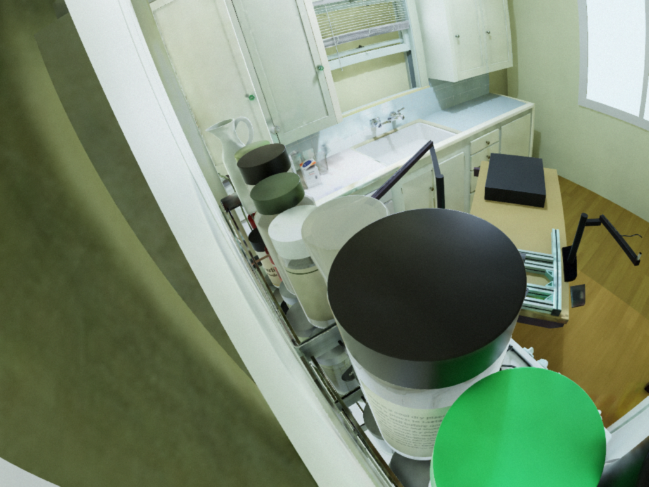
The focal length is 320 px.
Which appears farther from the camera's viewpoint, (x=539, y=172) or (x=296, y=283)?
(x=539, y=172)

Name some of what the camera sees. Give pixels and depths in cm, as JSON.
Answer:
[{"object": "cabinet door", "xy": [266, 40], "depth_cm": 149.4}]

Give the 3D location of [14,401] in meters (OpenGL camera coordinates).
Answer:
(-0.214, -0.109, -0.127)

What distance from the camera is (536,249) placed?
4.272ft

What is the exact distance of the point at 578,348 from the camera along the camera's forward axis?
5.089 feet

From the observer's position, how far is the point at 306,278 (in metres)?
0.227

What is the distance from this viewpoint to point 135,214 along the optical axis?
1.549ft

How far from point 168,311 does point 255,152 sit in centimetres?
45.8

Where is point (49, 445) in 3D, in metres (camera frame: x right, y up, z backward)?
(-0.197, -0.144, -0.135)

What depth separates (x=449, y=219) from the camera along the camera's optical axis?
112 mm

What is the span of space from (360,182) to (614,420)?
2.220 meters

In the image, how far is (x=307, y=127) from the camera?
186.7 centimetres

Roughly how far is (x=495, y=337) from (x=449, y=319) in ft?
0.046

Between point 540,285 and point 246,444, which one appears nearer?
point 246,444

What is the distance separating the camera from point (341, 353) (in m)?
0.285

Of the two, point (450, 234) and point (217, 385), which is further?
point (217, 385)

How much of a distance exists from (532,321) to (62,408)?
1.449m

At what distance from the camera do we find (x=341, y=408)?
33.0 cm
